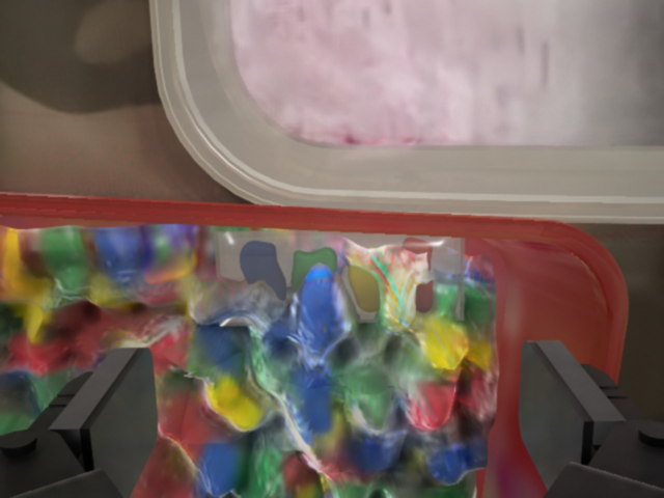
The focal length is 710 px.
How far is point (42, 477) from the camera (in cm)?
9.7
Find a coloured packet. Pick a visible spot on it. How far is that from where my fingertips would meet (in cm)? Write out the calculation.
Where the fingertips would meet: pixel (337, 381), depth: about 15.2 cm
Coloured packet: pixel (279, 407), depth: about 23.0 cm
Forward = object depth - fingertip depth = 23.0 - 15.2 = 7.8 cm
Right of the fingertips: about -1.8 cm
Down from the fingertips: about 2.3 cm
Distance = sqrt(forward^2 + right^2 + down^2) = sqrt(7.8^2 + (-1.8)^2 + 2.3^2) = 8.3 cm
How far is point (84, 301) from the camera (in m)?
0.225
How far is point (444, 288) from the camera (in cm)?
21.6
